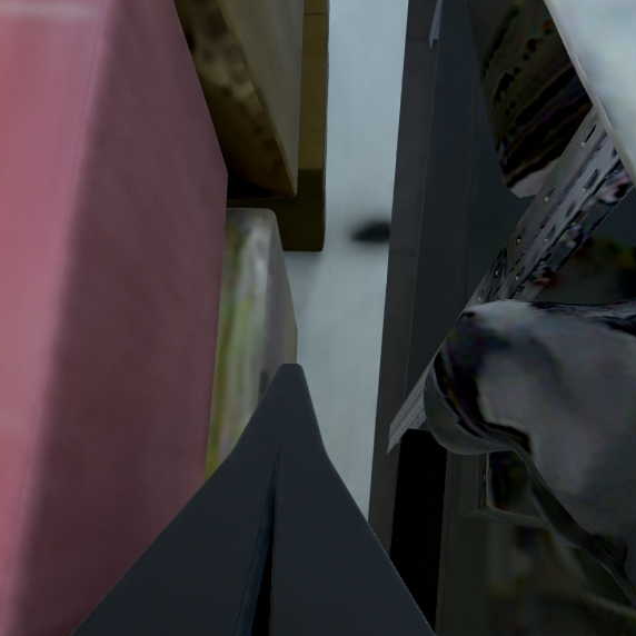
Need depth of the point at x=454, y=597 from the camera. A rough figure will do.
Estimated at 46 cm.
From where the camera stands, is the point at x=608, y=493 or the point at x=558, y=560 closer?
The point at x=608, y=493 is in front.
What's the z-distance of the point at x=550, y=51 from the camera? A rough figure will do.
Its depth is about 34 cm.
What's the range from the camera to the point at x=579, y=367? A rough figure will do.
Its depth is about 31 cm.
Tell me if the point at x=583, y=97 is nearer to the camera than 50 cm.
yes
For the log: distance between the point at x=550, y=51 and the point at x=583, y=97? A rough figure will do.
The distance is about 4 cm.
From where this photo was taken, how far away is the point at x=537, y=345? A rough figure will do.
That's 31 cm.
